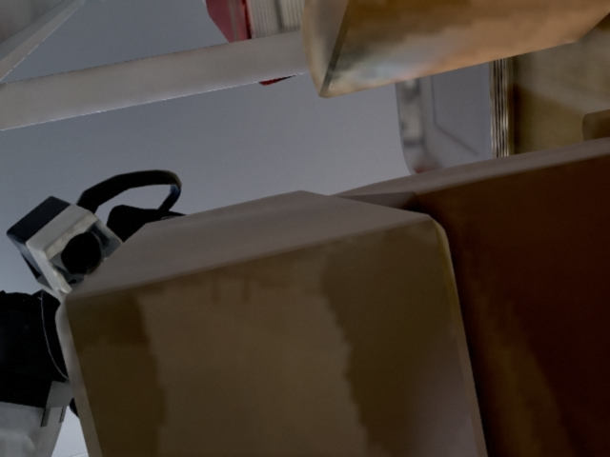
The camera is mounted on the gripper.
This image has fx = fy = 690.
excess range of the surface at x=599, y=115 relative to the surface at x=171, y=417:
5.5 inches
excess range of the surface at x=519, y=6 relative to the surface at x=352, y=319:
8.2 inches
excess range of the surface at x=177, y=251 relative to the surface at x=331, y=391:
1.1 inches
